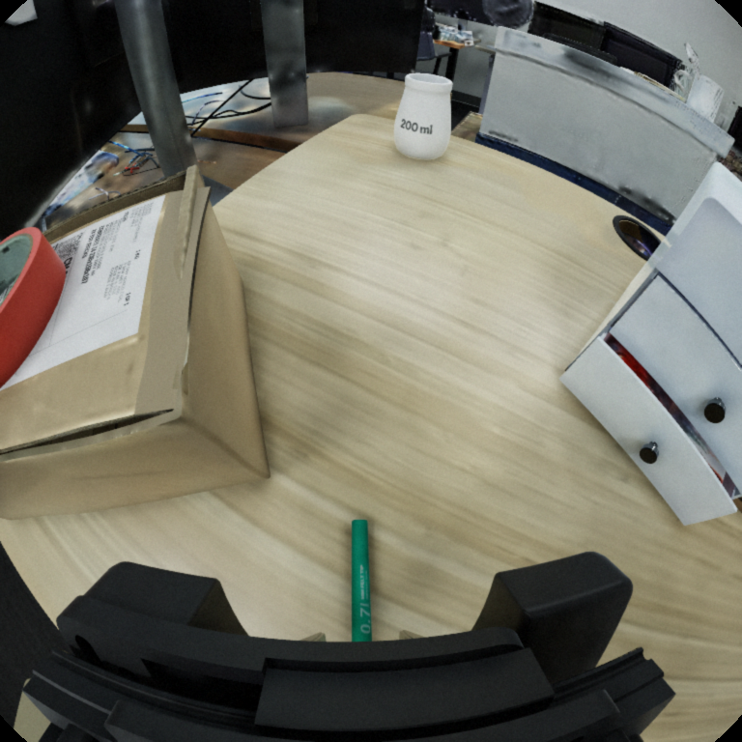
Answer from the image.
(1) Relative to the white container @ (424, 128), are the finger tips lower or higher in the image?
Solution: Lower
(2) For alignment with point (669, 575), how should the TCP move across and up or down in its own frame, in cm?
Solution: right: 21.9, down: 3.5
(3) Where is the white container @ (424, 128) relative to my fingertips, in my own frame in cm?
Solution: right: 7.4, up: 36.4, forward: 23.9
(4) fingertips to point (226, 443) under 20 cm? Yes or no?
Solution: Yes
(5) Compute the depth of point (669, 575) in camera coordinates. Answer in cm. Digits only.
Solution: 15.4
